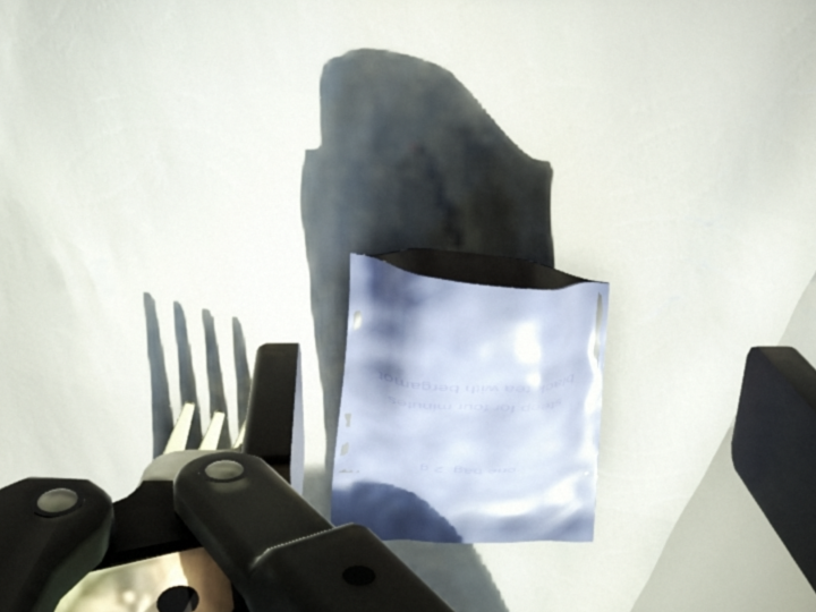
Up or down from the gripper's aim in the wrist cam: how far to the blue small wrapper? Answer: Down: 2.8cm.
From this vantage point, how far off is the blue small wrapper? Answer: Roughly 20.9cm.
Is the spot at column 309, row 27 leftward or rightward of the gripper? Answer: Left.
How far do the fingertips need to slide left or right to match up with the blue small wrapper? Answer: Left: 0.4cm.
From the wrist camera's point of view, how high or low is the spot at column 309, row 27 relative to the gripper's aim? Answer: Up: 5.2cm.
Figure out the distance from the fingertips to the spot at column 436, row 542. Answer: Roughly 7.1cm.
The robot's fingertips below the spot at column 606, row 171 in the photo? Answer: Yes.
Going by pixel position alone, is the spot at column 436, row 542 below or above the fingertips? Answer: Below.
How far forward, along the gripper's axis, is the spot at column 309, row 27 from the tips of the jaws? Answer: Roughly 4.1cm.
